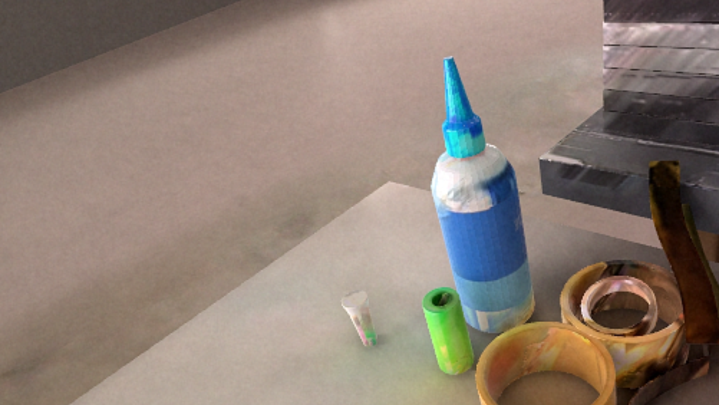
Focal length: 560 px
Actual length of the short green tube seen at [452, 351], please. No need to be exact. From one end to the other, the short green tube seen at [452, 351] is roughly 3 inches.
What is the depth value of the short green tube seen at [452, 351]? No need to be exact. The short green tube seen at [452, 351] appears at a camera distance of 16 inches.
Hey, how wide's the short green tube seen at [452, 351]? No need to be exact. In reality, the short green tube seen at [452, 351] is 1 inch wide.
